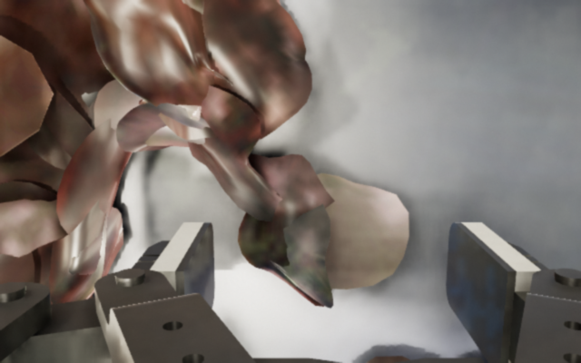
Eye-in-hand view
In this picture, how far from the camera is the spot at (64,360), in m? Round it.
It's 0.09 m away.
I'm wondering how far the spot at (242,169) is from the spot at (0,24). Give it in m. Round it.
Somewhere around 0.06 m.
How far back from the lens is the spot at (300,93), in m? Round it.
Close to 0.14 m.
